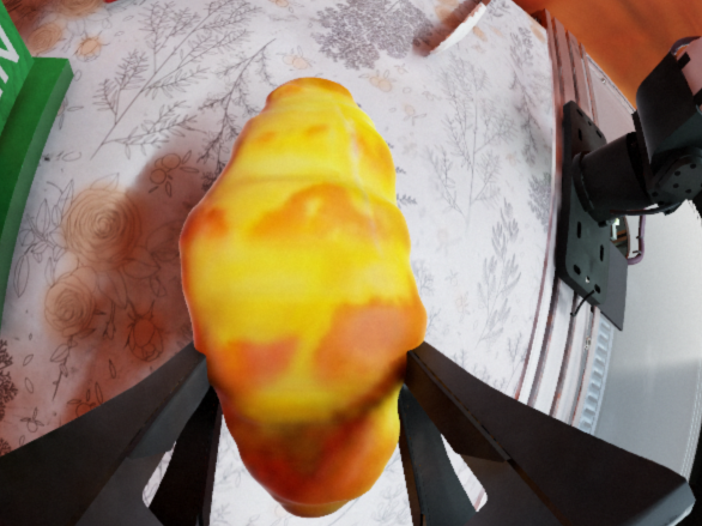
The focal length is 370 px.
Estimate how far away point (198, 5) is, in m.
0.210
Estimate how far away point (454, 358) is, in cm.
19.4
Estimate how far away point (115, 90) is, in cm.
17.9
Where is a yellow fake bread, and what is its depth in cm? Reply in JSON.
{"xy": [272, 306], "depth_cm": 7.5}
